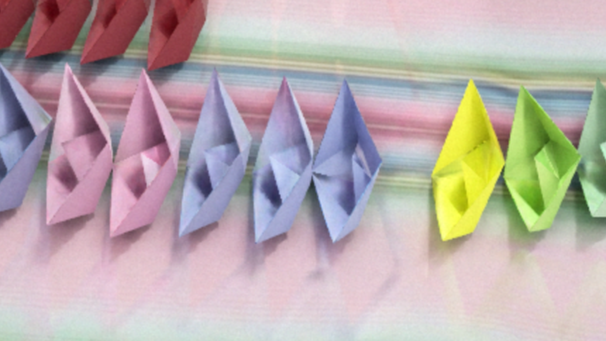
* **est. distance the lime paper boat at (529, 159) to the pink paper boat at (150, 175):** 177 mm.
* **est. distance the periwinkle paper boat at (4, 189) to the surface at (451, 116):** 212 mm.
* **est. distance the surface at (281, 38) to the surface at (92, 323):** 173 mm.
* **est. distance the surface at (537, 203) to the surface at (147, 23):** 210 mm.
* **est. distance the surface at (79, 162) to the surface at (254, 61):** 103 mm.
* **the surface at (281, 38) distance to camera:** 706 mm.
* **the lime paper boat at (529, 159) camera depth:** 675 mm.
